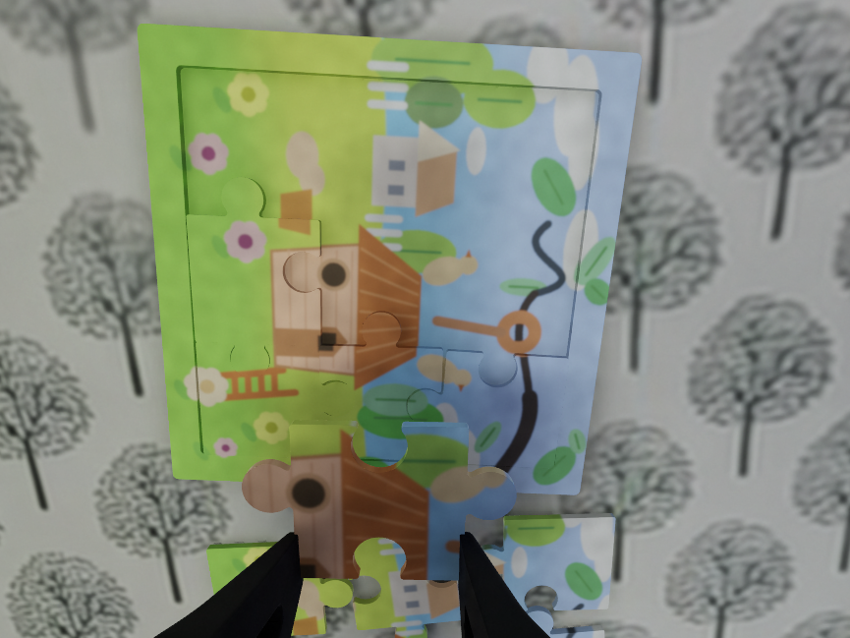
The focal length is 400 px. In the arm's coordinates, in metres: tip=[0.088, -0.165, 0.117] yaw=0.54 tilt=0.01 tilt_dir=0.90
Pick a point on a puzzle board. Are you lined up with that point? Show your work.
Puzzle board: at (489, 163)
Where the gripper would land: (392, 458)
Error right in the image ≈ 0.032 m
Error up in the image ≈ 0.100 m
Image right, in the arm's axes = (cos(yaw), sin(yaw)) = (cos(0.54), sin(0.54)) = (0.858, 0.514)
Image up, in the arm's axes = (-sin(yaw), cos(yaw)) = (-0.514, 0.858)
Move = error right * image right + error up * image up = 0.032 * (0.858, 0.514) + 0.100 * (-0.514, 0.858) = (-0.024, 0.102) m
New position = tip + move = (0.088, -0.165) + (-0.024, 0.102) = (0.064, -0.063) m
Length of the move = sqrt((-0.024)^2 + 0.102^2) = 0.105 m
Lined up (within 0.02 m)? 0.105 >= 0.02, so no
